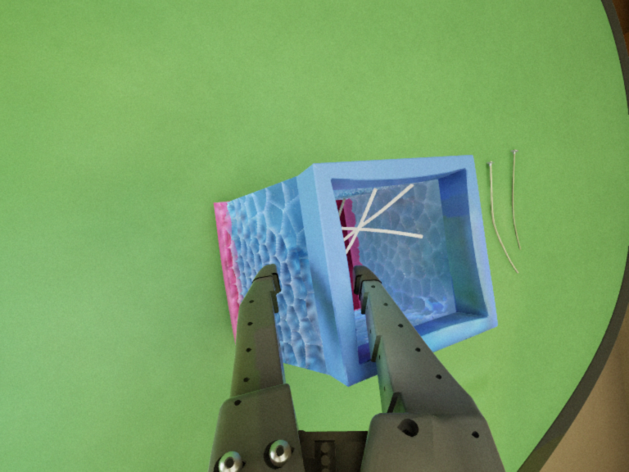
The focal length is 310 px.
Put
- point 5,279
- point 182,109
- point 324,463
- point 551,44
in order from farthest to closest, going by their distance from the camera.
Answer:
1. point 551,44
2. point 182,109
3. point 5,279
4. point 324,463

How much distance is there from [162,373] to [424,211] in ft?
0.730

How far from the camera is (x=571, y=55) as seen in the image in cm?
49.5

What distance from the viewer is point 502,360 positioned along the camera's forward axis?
39.2cm

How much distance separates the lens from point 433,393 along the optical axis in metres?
0.085

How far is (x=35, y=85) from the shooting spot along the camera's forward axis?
21.1 centimetres

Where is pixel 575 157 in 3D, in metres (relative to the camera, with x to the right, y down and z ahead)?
(0.409, -0.123, 0.485)

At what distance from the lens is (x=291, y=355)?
178 millimetres

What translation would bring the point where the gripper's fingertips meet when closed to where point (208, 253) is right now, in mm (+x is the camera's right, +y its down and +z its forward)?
(-87, 0, 114)

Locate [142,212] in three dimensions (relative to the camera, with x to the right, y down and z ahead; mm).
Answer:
(-130, -18, 234)

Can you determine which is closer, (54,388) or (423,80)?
(54,388)

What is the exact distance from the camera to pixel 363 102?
32.3 cm

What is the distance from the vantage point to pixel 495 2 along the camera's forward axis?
421 millimetres

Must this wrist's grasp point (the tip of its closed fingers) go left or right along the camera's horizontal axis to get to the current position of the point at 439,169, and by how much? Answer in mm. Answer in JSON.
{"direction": "right", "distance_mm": 59}

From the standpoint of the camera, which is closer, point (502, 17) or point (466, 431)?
point (466, 431)

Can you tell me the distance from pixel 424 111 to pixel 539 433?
450 mm

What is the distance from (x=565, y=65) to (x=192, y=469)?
0.707 m

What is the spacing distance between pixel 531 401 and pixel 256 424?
48.8 centimetres

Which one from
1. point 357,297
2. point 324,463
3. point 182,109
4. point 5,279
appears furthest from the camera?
point 357,297

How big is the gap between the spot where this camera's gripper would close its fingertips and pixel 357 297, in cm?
17.8

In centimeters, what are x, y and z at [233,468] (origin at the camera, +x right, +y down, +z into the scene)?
(-1.6, 4.7, 6.2)

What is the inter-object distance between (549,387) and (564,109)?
1.358ft

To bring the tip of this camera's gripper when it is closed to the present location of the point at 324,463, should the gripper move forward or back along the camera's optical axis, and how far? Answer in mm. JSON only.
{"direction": "back", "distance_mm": 70}

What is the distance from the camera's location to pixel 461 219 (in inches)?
6.32

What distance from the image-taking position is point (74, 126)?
219 millimetres

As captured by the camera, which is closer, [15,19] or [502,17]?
[15,19]

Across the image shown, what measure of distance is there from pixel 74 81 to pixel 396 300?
0.927 feet
